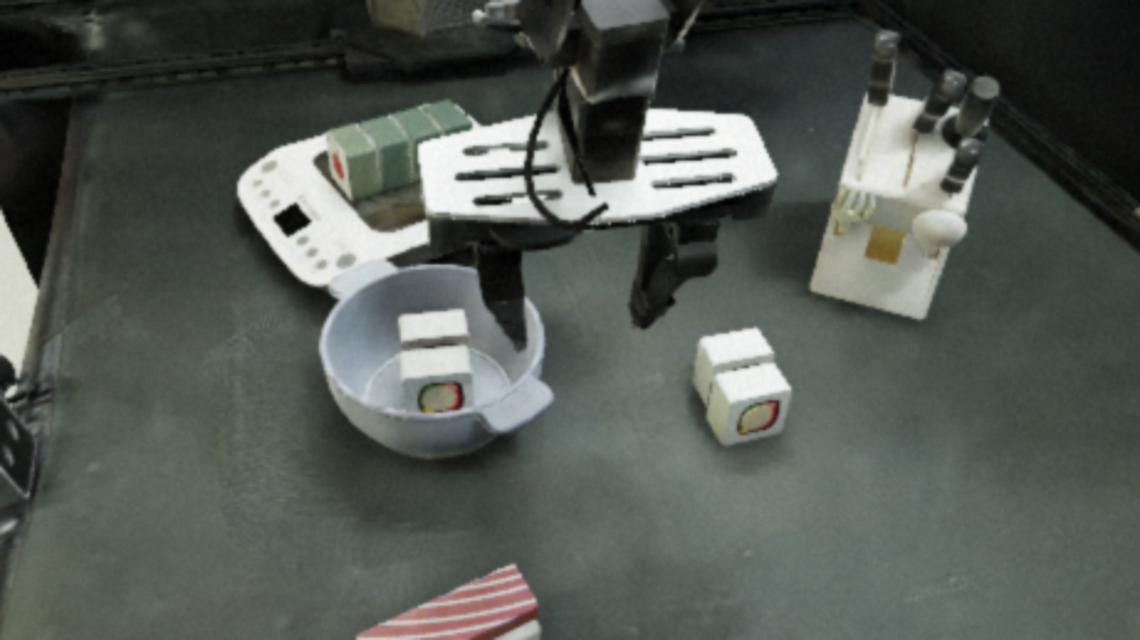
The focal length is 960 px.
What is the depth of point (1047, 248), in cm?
68.5
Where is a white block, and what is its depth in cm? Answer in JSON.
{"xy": [735, 354], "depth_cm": 53.6}
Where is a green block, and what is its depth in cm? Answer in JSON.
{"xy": [352, 179], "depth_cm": 62.8}
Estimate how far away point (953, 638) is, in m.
0.449
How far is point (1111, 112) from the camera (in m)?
0.717
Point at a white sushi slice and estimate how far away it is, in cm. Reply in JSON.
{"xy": [735, 404], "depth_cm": 51.1}
